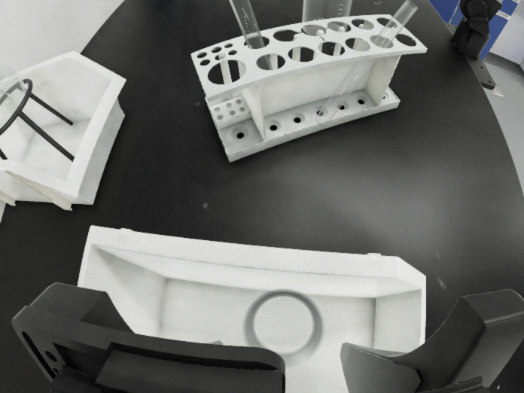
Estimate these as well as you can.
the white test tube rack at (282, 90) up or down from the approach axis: up
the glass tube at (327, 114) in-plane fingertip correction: 45 millimetres to the right, then 126 millimetres up
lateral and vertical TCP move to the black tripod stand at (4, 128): 261 millimetres to the left, then 149 millimetres up
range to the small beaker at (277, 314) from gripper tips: 71 millimetres
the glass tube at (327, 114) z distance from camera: 260 millimetres
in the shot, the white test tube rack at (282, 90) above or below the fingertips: above
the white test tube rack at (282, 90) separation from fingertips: 232 millimetres
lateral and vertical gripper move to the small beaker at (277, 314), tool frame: 5 millimetres to the left, then 30 millimetres down
